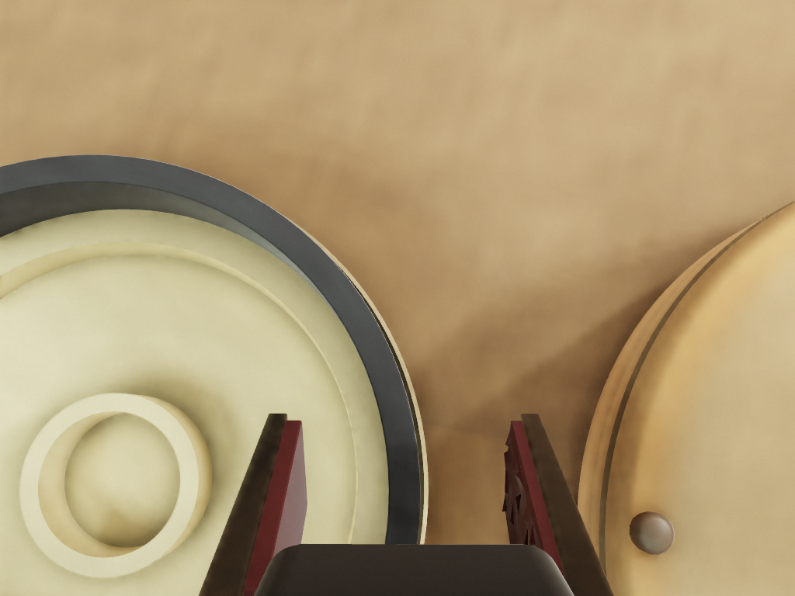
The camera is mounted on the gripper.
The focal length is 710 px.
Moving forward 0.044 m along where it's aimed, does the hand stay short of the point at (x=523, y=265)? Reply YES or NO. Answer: YES
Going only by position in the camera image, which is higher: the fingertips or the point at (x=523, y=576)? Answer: the fingertips
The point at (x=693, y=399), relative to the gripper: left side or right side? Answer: right
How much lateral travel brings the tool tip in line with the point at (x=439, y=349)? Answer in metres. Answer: 0.010 right
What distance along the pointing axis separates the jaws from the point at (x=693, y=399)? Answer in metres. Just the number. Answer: 0.012
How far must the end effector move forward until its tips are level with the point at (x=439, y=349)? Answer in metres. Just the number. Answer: 0.061
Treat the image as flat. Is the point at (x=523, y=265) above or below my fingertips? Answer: above
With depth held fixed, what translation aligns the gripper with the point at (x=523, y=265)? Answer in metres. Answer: 0.035 right, 0.012 up
